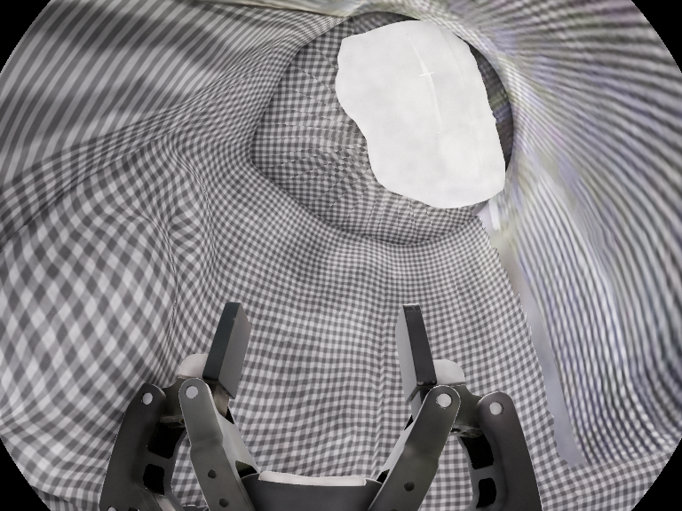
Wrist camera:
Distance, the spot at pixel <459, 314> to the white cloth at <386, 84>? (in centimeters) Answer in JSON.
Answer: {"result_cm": 23.3}
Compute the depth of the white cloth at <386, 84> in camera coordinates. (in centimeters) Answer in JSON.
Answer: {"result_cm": 19.0}
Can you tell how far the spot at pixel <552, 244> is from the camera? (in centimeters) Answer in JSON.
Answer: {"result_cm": 16.6}
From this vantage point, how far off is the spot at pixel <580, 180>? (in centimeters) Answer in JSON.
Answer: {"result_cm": 12.2}
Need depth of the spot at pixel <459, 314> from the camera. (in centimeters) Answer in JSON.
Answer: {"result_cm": 25.7}
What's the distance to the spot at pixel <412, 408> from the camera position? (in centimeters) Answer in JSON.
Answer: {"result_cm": 8.6}
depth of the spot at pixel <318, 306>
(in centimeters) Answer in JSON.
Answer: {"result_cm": 24.7}
